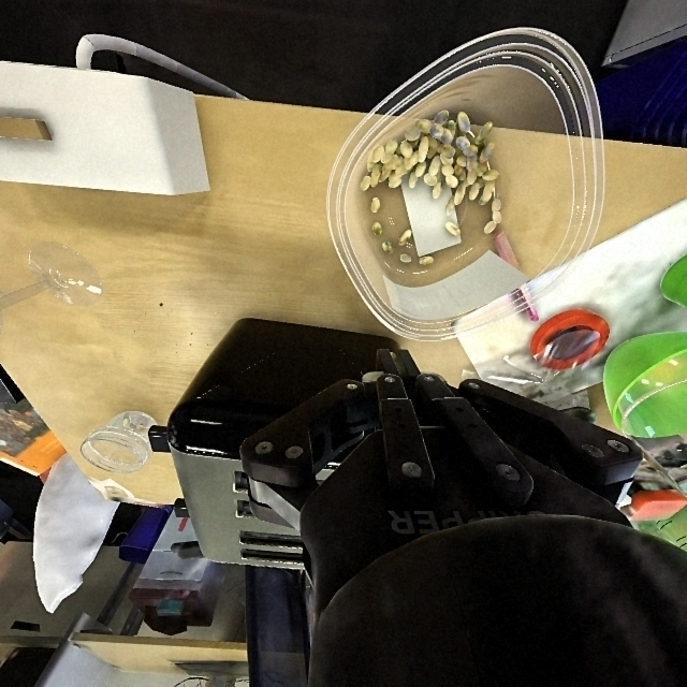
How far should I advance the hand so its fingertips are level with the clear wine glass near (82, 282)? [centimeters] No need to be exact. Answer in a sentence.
Along the tool axis, the clear wine glass near (82, 282) sits beyond the tool tip by 18 centimeters.
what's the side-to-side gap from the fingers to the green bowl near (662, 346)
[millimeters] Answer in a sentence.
Measured left/right from the fingertips, the green bowl near (662, 346) sits 331 millimeters to the right.
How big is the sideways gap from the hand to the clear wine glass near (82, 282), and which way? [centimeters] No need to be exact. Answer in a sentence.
The left/right displacement of the clear wine glass near (82, 282) relative to the tool tip is 35 centimeters to the left.
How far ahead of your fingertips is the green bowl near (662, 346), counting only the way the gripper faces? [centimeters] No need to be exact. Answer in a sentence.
Looking down the gripper's axis, the fingertips are behind the green bowl near (662, 346) by 13 centimeters.
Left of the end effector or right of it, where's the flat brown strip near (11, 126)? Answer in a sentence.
In this image, the flat brown strip near (11, 126) sits on the gripper's left.
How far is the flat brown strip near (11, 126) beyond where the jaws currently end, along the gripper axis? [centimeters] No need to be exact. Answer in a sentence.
The remaining forward travel before the fingers are even with the flat brown strip near (11, 126) is 9 centimeters.
